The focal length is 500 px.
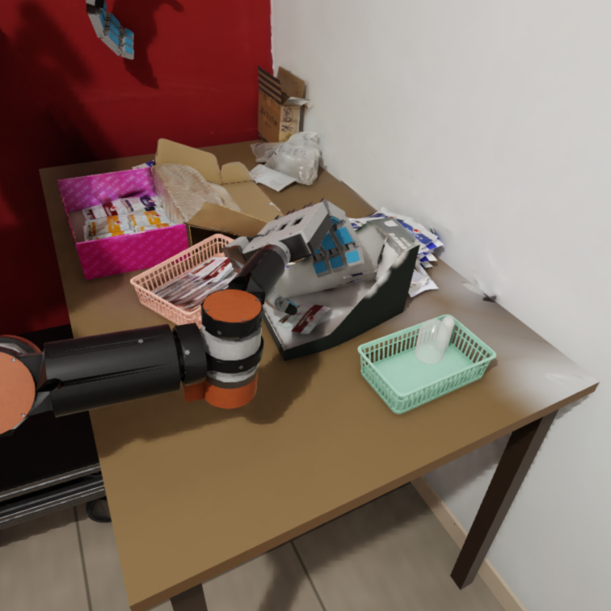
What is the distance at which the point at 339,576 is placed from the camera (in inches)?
50.96

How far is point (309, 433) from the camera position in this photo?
0.73 meters

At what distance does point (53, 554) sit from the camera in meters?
1.33

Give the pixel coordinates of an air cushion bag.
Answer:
(305, 173)

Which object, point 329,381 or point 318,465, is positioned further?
point 329,381

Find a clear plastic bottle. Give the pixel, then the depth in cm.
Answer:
(429, 334), 80.5 cm

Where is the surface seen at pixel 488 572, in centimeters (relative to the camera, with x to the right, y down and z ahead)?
(46.2, 67.3, 126.2)

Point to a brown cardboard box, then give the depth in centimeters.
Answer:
[273, 111], 152.7 centimeters

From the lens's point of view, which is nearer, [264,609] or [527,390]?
[527,390]

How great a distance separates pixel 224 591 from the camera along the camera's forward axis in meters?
1.26

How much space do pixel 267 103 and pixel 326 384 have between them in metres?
1.09

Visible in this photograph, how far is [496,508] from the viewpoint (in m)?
1.05

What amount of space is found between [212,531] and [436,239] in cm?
74.0

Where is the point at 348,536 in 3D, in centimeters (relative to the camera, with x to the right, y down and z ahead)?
(11.9, 63.1, 137.8)

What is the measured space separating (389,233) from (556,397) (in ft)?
1.26

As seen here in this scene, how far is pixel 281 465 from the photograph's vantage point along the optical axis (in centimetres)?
68.4

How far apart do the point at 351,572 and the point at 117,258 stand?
0.97 meters

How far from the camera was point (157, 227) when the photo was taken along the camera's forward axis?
1110mm

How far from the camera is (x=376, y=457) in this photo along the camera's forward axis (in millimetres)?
696

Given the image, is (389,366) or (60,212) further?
(60,212)

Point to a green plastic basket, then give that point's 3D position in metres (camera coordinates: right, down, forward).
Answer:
(416,381), at (0.180, 0.123, 0.809)

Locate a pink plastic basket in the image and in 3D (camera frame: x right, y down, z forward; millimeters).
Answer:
(179,319), at (-221, 24, 890)
